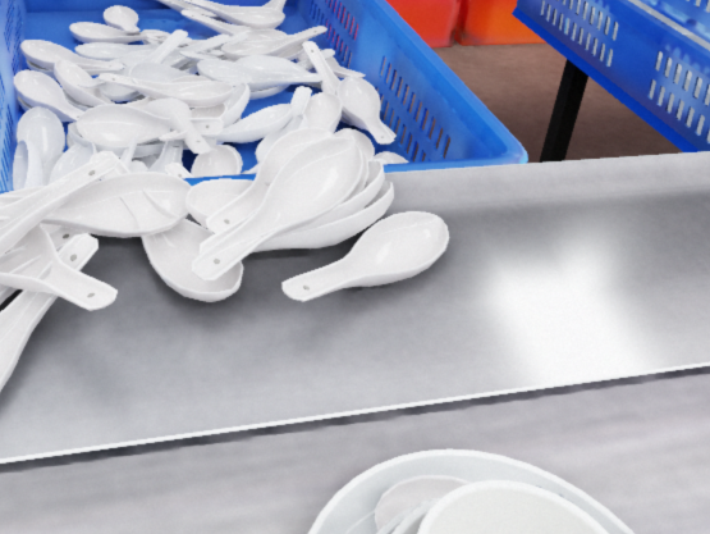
Prompt: If I'm looking through this camera, how far away is the blue crate at column 639, row 73?
Response: 899 millimeters

Prompt: Do you think the spot at column 380, row 310 or the spot at column 614, row 36 is closer to the camera?
Response: the spot at column 380, row 310

Prompt: Find the depth of the spot at column 257, row 12.
Response: 962 millimeters

